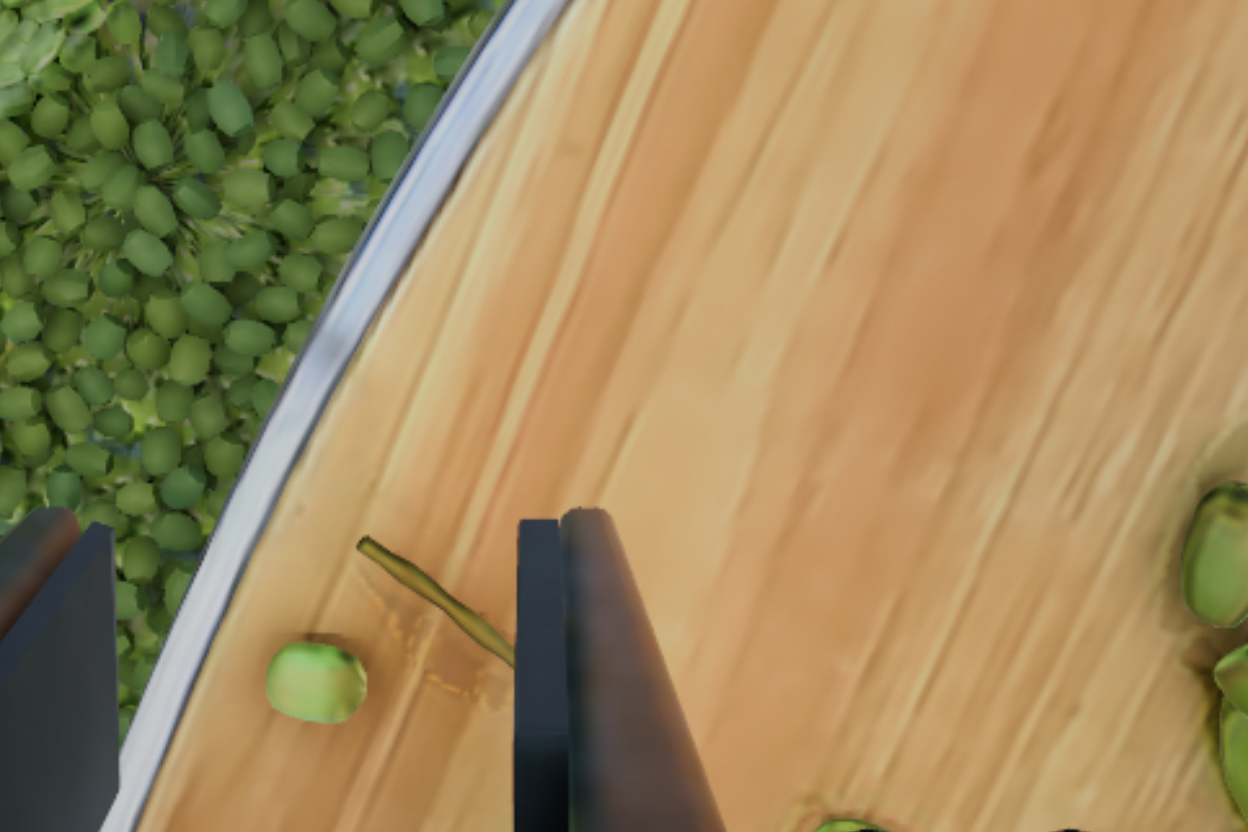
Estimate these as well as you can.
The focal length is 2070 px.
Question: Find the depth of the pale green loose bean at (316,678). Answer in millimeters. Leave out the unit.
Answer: 276

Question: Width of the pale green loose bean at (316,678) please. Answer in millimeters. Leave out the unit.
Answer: 14

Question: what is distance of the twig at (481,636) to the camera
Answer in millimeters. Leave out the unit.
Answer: 280

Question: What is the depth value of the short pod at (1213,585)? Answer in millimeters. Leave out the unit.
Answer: 274

